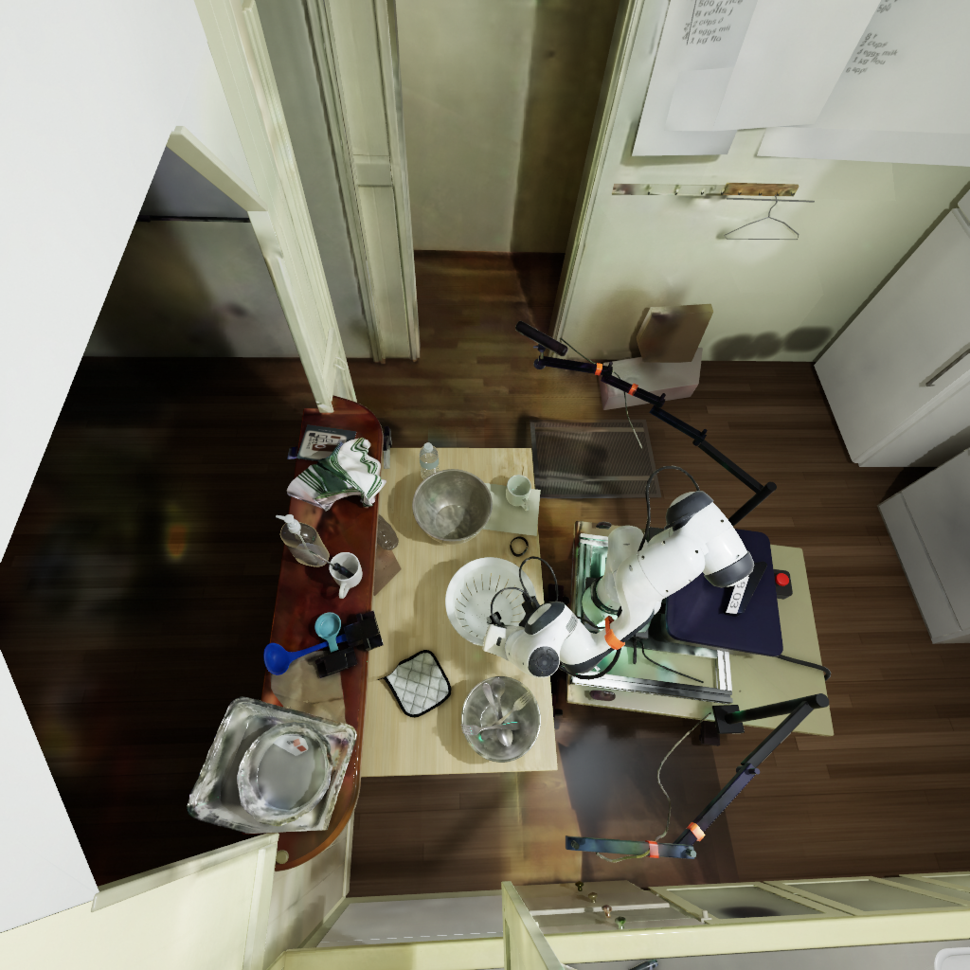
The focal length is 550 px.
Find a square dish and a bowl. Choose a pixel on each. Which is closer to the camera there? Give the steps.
Square dish: pixel (287, 780), depth ≈ 134.9 cm
Bowl: pixel (466, 522), depth ≈ 187.1 cm
Depths: 134.9 < 187.1
Closer: square dish
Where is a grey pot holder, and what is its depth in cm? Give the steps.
Pixel: (425, 680)
Edge pixels: (401, 661), (436, 706)
Size in the image = √((436 − 401)² + (706 − 661)²) = 57 px
Actual size ≈ 16.7 cm
Depth = focal length × actual size ÷ size in the image = 550 × 16.7 ÷ 57 = 161.1 cm
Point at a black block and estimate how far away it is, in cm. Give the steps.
Pixel: (370, 634)
Edge pixels: (335, 639), (378, 627)
Size in the image = √((378 − 335)² + (639 − 627)²) = 45 px
Actual size ≈ 12.3 cm
Depth = focal length × actual size ÷ size in the image = 550 × 12.3 ÷ 45 = 150.3 cm
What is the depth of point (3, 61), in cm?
50.6
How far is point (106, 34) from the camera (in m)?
0.660
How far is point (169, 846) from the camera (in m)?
2.162
